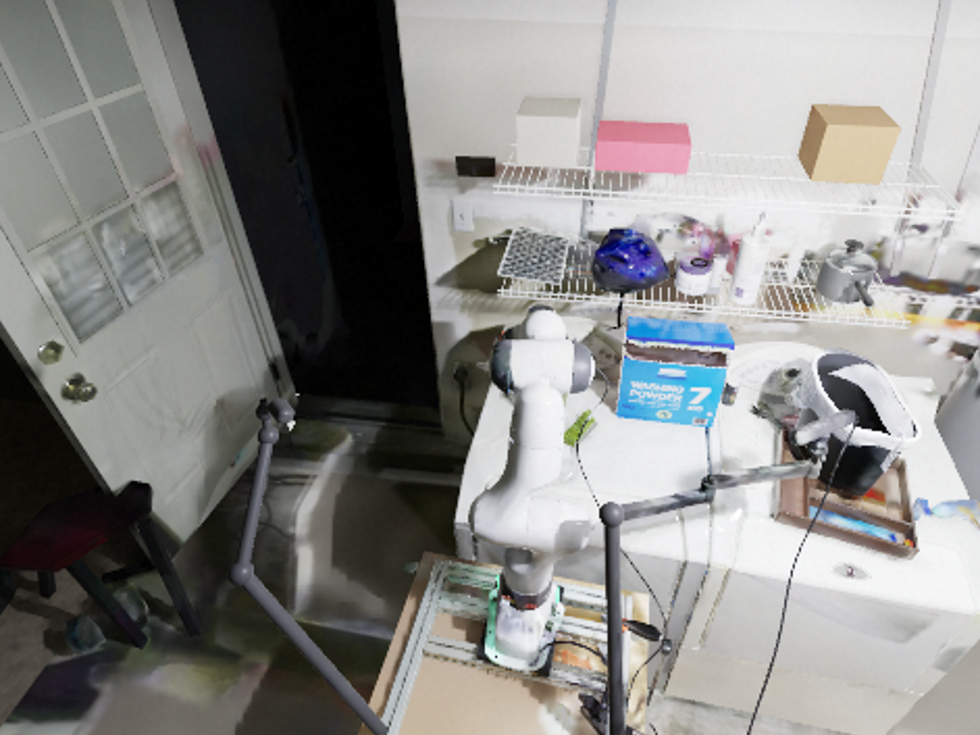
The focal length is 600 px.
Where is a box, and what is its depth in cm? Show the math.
Location: (829, 134)
Edges: (846, 183), (851, 106)
Size in the image = √((851 − 846)² + (183 − 106)²) = 77 px
Actual size ≈ 21.1 cm
Depth = focal length × actual size / size in the image = 600 × 21.1 / 77 = 164.4 cm
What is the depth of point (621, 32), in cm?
165.4
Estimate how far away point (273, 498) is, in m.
2.67
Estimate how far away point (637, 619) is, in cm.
148.2
